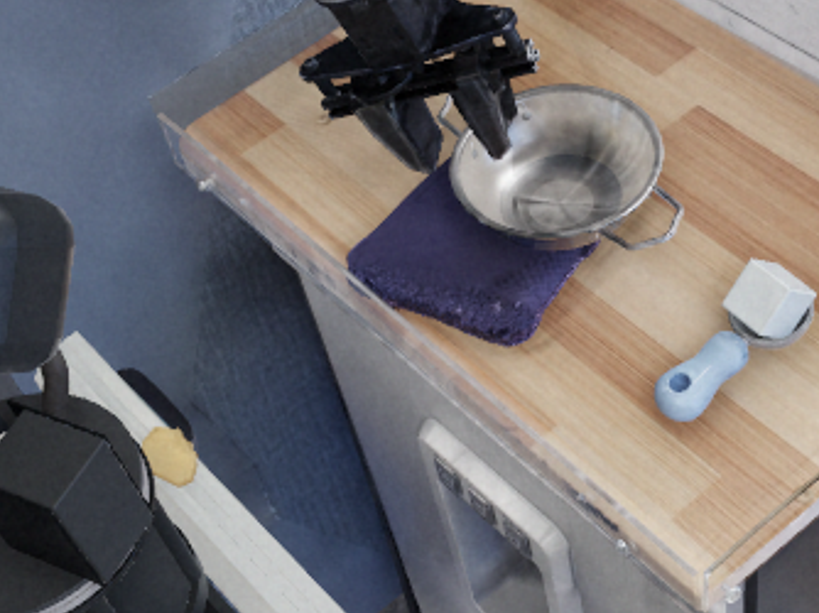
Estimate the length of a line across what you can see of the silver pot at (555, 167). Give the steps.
Physical size ≈ 9.7 cm
Edges: (448, 167), (662, 167)
Size in pixels = 662 - 448 = 214 px
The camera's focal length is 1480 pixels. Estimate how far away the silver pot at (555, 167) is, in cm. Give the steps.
Depth = focal length · physical size / size in pixels = 1480 · 9.7 / 214 = 67.1 cm
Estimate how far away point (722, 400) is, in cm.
63.7
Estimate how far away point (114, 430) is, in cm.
53.2
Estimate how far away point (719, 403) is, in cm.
63.6
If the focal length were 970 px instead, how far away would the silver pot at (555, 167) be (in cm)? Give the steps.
Depth = focal length · physical size / size in pixels = 970 · 9.7 / 214 = 44.0 cm
